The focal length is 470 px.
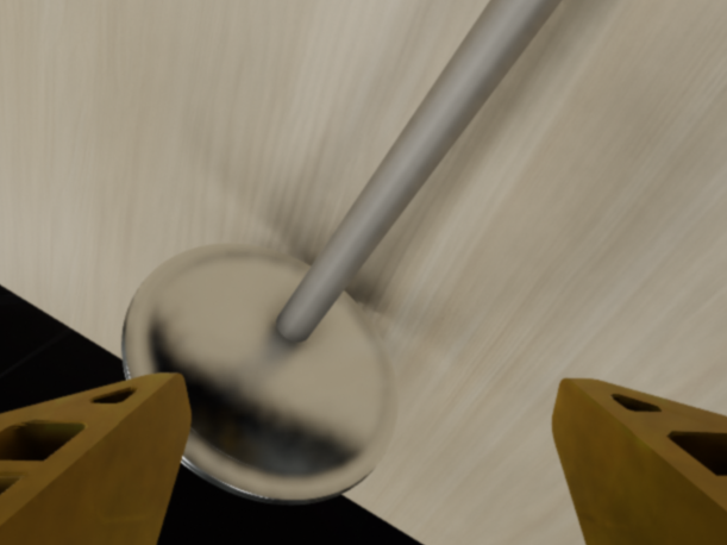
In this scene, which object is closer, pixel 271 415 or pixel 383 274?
pixel 271 415

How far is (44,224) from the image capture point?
383mm

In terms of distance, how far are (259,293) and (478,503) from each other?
24.8 cm

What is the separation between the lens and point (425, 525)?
0.408m

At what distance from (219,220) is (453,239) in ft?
0.524

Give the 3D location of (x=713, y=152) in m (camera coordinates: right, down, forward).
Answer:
(0.154, -0.054, 0.209)

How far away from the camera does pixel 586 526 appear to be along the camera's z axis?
8.5cm

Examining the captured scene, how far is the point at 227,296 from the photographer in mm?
235

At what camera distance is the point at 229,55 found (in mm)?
257

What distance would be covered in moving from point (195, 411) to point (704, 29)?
0.260 meters

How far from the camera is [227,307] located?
0.230 metres

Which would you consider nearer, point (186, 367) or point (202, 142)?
point (186, 367)

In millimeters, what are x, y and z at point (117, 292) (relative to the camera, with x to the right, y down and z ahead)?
(-208, 15, 395)

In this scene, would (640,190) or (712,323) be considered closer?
(640,190)

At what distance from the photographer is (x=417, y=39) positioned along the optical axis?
0.222 meters

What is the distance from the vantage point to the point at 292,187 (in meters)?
0.288

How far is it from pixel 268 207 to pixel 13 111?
215mm
